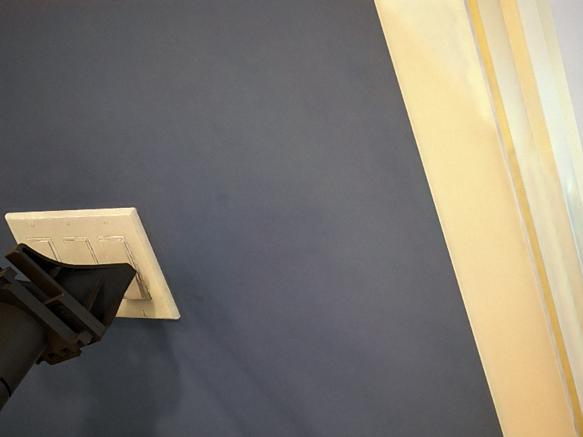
How far apart are the spot at (130, 291) and the spot at (85, 214) in real space, point to point? Measure in centimeters. Leave out the unit. -> 8.1
how far is the light switch rocker at (78, 254) from the light switch panel at (67, 228) in real life
Measure in centimeters. Leave out the unit. -> 2.7
Need depth of the spot at (85, 214) from the camera. Measure in centimeters. Leave out the unit. -> 91.5
What distance separates the light switch rocker at (78, 254) from the camera? Measure in centimeters. Leave out the unit. -> 94.5
